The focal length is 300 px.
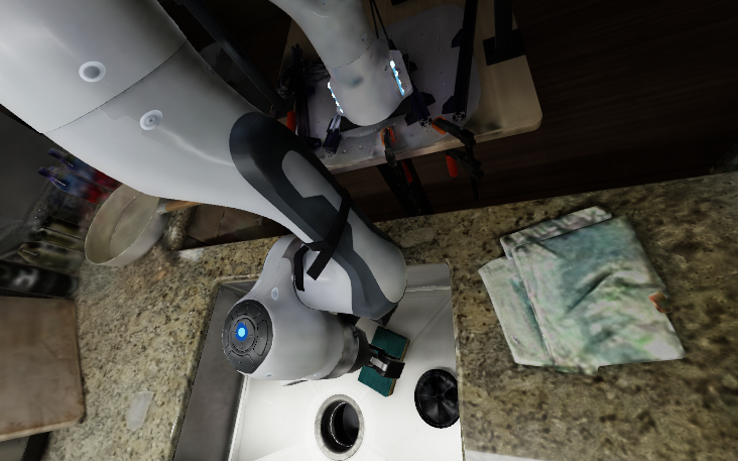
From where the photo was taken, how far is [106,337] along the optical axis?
747mm

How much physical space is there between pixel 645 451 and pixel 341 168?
2.157 ft

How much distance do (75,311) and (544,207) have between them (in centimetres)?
118.9

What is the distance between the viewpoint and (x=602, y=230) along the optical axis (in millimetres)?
401

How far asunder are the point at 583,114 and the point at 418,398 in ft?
5.050

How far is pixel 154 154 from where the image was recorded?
0.192 m

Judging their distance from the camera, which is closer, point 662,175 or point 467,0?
point 467,0

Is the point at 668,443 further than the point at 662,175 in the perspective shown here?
No

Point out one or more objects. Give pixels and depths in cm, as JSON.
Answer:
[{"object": "oil bottle", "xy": [57, 256], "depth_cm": 89.1}, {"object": "black sink stopper", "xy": [443, 412], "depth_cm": 52.0}, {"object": "dark bottle", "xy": [0, 277], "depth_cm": 76.3}]

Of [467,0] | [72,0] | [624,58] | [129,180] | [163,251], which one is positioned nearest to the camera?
[72,0]

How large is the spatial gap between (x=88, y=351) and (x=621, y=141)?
2.004m

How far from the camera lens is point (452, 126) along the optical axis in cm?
57.5

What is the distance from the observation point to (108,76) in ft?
0.537

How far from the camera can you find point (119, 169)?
200 mm

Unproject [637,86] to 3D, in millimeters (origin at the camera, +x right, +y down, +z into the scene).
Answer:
(1248, -667, 1361)

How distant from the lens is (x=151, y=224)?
0.790m

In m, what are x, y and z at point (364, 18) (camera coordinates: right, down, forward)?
(-0.007, -0.367, 0.521)

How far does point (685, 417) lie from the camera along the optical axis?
0.313 metres
